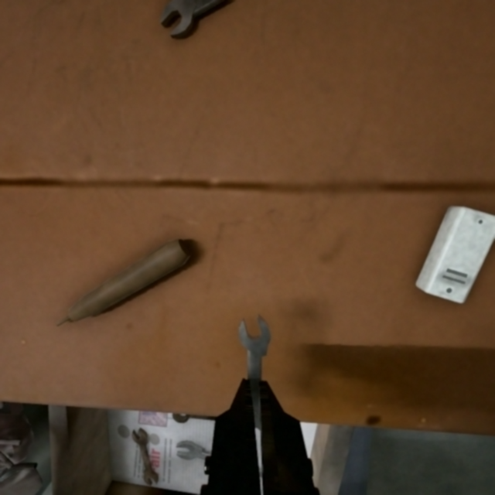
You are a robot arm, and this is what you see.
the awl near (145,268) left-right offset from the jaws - left: 2.4 inches
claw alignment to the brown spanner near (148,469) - left: 4.9 inches, down: 9.7 inches
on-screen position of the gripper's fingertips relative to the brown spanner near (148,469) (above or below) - above
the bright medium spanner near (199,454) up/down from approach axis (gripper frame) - down: 8.6 inches
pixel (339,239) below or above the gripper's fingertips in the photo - above
